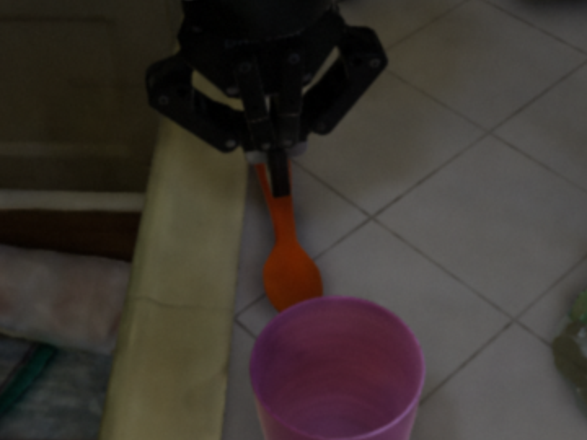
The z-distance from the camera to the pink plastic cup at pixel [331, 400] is 52.9 cm.
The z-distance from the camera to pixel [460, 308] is 58.8 cm.
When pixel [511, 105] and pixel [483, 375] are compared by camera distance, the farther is pixel [511, 105].
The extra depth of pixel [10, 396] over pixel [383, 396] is 26.6 cm.
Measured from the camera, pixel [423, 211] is 64.0 cm away.
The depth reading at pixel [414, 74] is 73.1 cm.
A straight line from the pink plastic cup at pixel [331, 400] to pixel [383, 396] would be 3.0 cm long.
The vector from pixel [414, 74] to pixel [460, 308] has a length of 20.7 cm.
